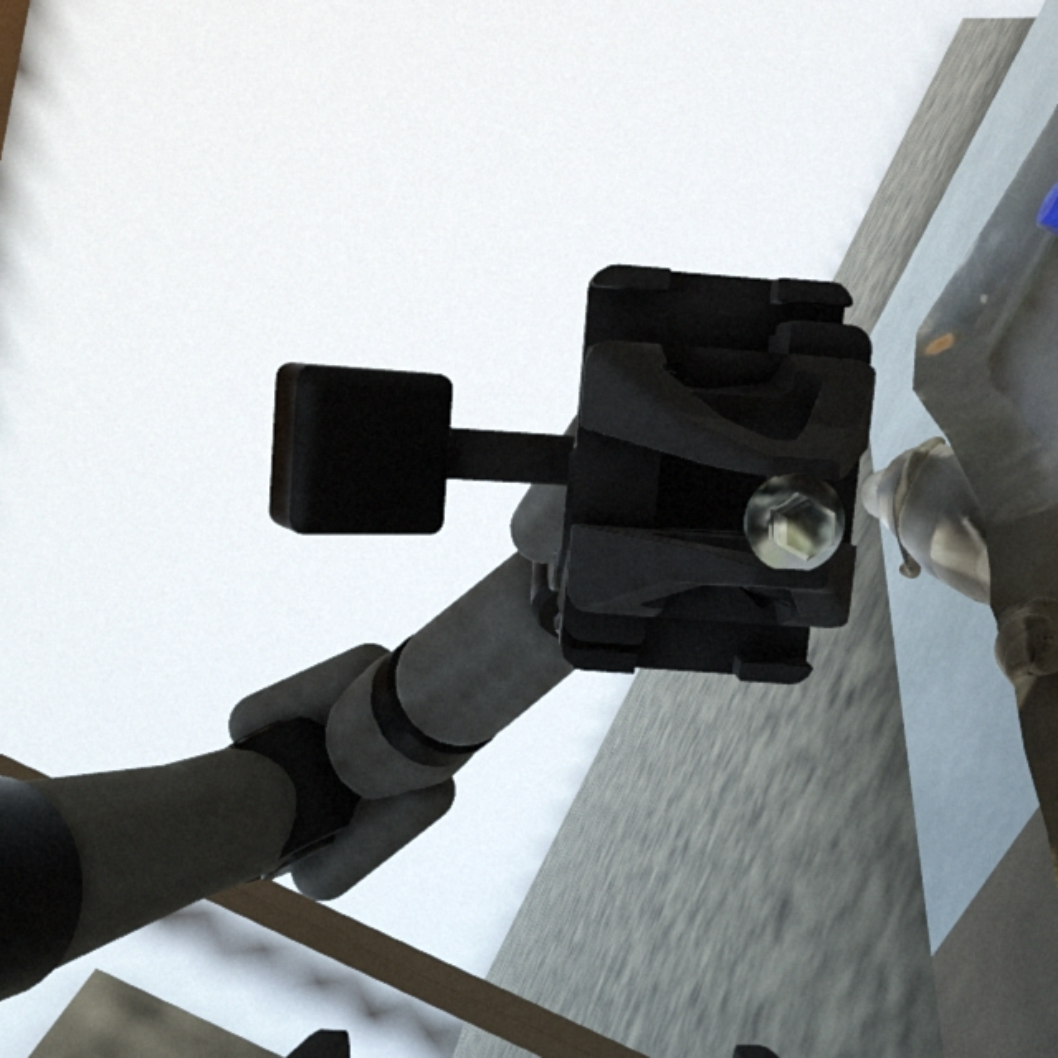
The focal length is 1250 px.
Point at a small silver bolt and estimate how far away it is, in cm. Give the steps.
Pixel: (804, 529)
Opposite edges: (744, 518), (844, 523)
Size in the image = √((844 − 744)² + (523 − 518)²) = 100 px
Physical size ≈ 1.8 cm
Distance from the camera = focal length × physical size ÷ size in the image = 1250 × 1.8 ÷ 100 = 22.5 cm
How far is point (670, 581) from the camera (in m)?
0.255
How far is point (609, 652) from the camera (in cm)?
31.8
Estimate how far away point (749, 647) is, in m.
0.327
